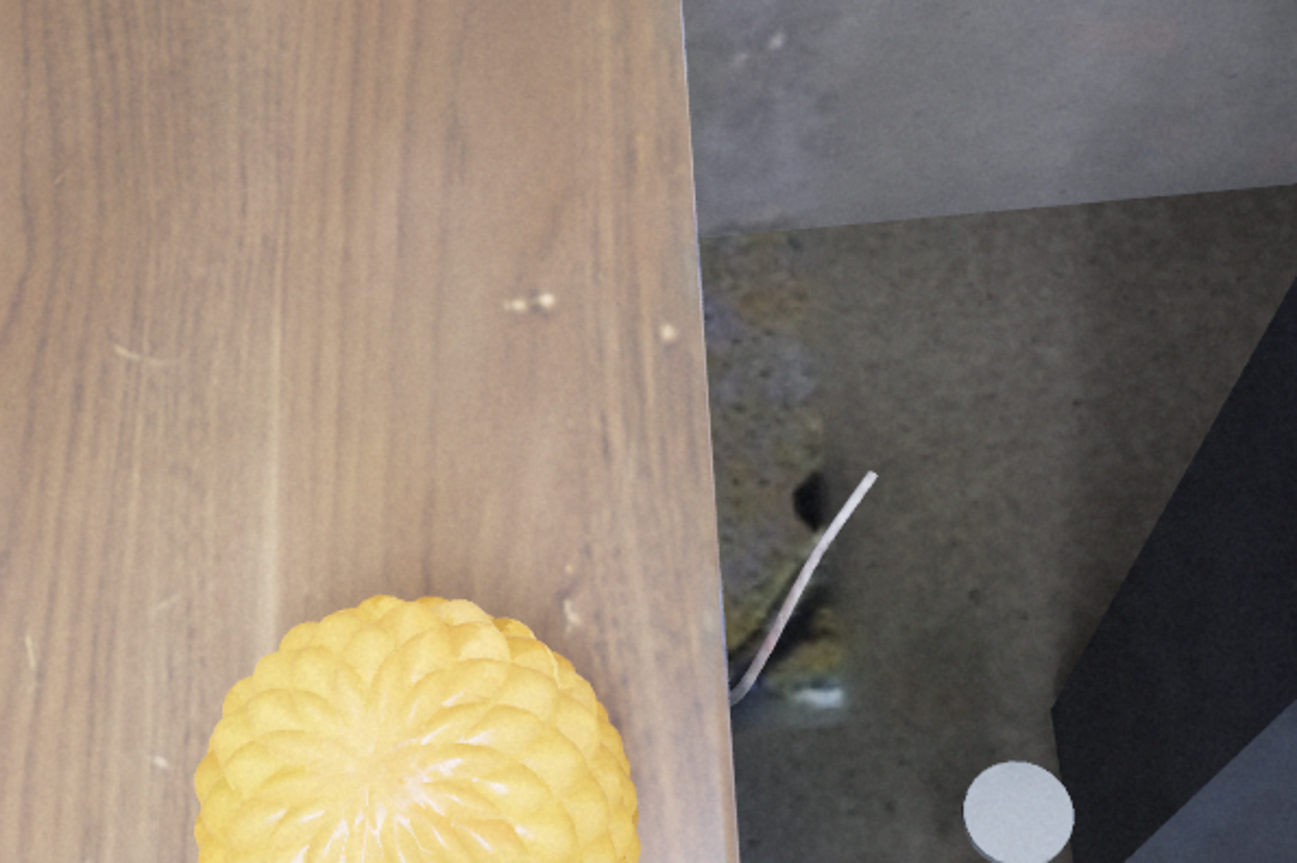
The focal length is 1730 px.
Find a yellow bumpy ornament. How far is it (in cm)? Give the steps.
Location: (417, 735)
Endpoints: (196, 820), (638, 820)
Apparent size = 638 - 196 = 442 px
True size ≈ 8.4 cm
Depth = focal length · true size / apparent size = 1730 · 8.4 / 442 = 32.9 cm
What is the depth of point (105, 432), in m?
0.451
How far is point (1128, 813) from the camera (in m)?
1.020
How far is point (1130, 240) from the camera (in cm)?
135.2
